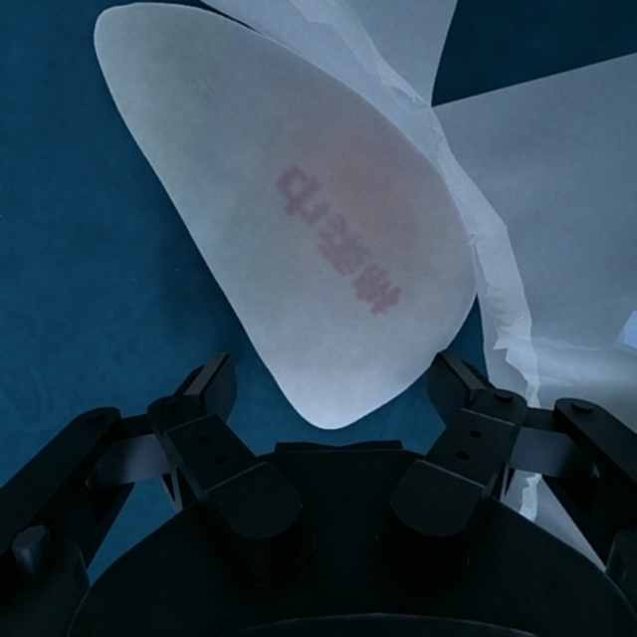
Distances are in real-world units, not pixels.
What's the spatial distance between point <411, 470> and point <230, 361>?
~0.094 meters
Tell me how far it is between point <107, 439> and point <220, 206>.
~0.069 meters
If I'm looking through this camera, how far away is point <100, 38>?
~0.092 meters
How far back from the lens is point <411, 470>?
~0.063 meters
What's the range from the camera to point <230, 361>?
~0.140 meters
